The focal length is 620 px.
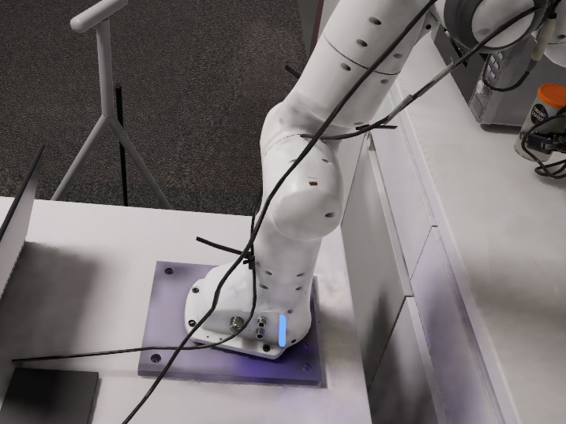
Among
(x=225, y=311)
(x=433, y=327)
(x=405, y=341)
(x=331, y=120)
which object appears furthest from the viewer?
(x=405, y=341)

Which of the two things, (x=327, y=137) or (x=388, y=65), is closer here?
(x=388, y=65)

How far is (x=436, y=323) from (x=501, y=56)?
1.857 ft

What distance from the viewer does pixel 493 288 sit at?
1002 mm

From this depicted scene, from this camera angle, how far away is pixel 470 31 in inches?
26.27

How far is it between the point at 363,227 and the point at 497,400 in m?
0.84

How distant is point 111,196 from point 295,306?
1558 mm

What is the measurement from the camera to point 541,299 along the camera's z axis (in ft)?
3.27

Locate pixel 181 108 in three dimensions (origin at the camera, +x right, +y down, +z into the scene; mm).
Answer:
(-482, -492, 2926)

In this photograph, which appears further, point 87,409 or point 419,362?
point 419,362

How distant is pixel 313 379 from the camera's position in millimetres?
1021

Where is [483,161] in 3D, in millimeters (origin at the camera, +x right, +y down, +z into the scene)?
(414, -104, 1279)

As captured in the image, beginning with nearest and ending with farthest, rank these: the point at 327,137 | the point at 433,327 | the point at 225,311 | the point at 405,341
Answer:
the point at 327,137
the point at 225,311
the point at 433,327
the point at 405,341

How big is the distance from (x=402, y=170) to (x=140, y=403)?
795 millimetres

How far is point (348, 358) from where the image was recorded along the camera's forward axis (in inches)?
42.59

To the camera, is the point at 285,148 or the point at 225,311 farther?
the point at 225,311

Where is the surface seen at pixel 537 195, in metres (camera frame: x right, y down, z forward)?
(0.498, -0.032, 1.213)

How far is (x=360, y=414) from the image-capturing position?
1002 millimetres

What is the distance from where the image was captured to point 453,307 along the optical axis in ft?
3.48

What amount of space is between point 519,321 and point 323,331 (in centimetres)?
33.9

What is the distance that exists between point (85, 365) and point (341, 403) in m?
0.42

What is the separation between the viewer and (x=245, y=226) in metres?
1.31

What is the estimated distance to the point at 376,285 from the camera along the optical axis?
60.99 inches
